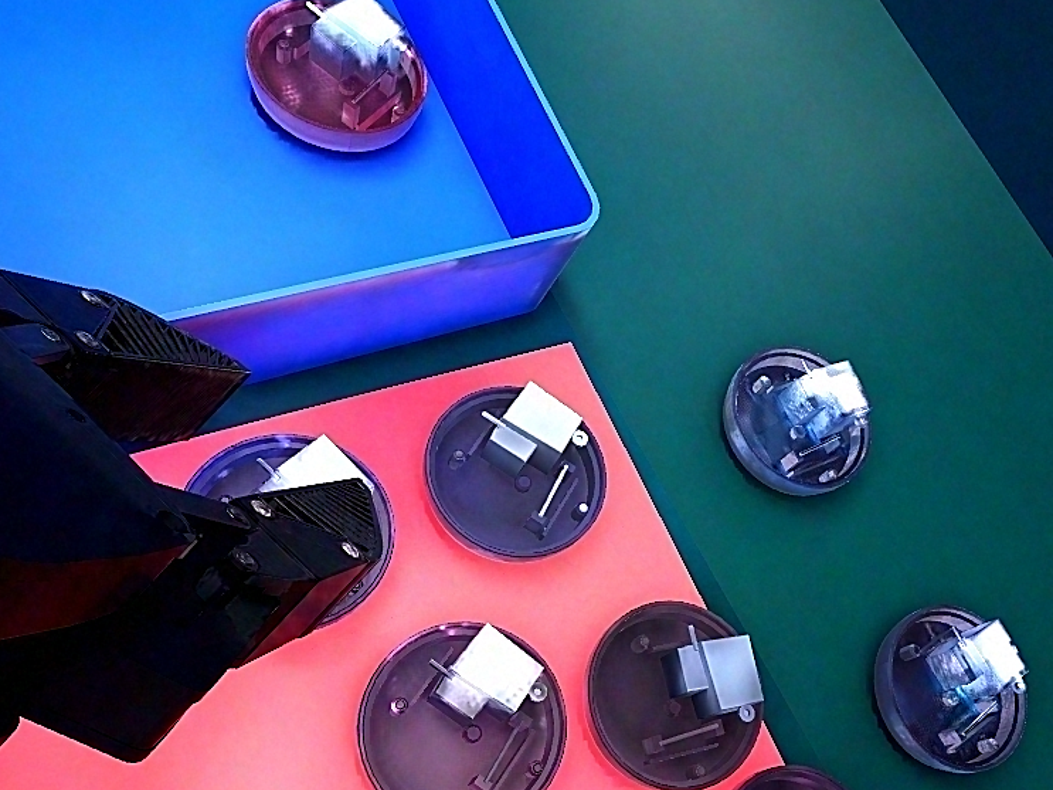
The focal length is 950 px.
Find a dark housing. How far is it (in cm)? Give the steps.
Location: (486, 473)
Edge pixels: (485, 388), (543, 560)
Apparent span = sqrt((543 - 485)^2 + (560 - 388)^2) = 182 px
Actual span ≈ 6.5 cm
Distance = focal length * actual span / apparent span = 950 * 6.5 / 182 = 33.9 cm
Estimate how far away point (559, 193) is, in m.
0.342
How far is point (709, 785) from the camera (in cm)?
31.3
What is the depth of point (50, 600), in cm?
11.3
